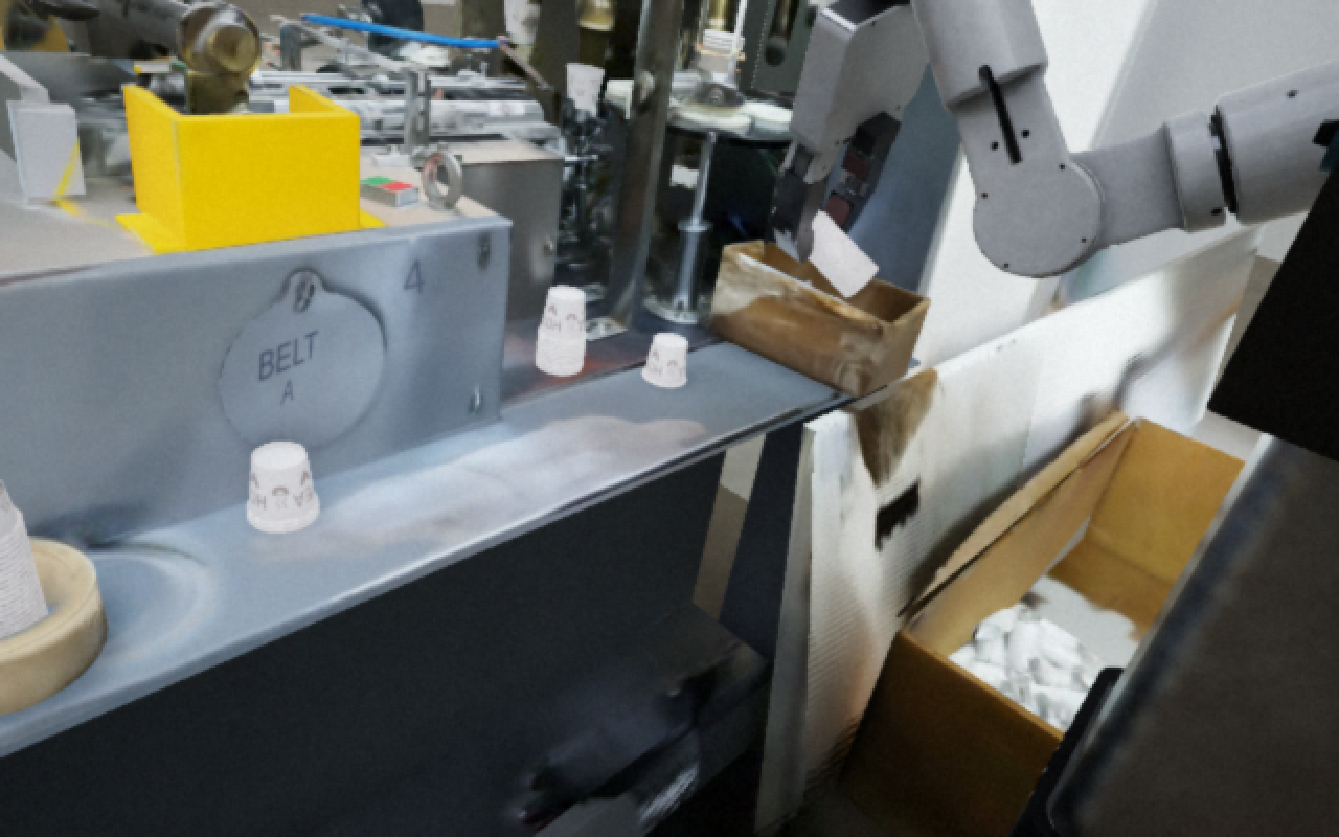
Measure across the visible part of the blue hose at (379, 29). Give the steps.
Physical span ≈ 22.5 cm
Opposite edges: (299, 17), (499, 47)
Span in the image = √((499 - 299)² + (47 - 17)²) = 202 px
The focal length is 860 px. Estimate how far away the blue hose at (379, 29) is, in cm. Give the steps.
Depth = focal length × physical span / span in the image = 860 × 22.5 / 202 = 95.8 cm
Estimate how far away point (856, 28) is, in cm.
71.0
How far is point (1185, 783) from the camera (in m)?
0.325
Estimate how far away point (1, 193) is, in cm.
57.7
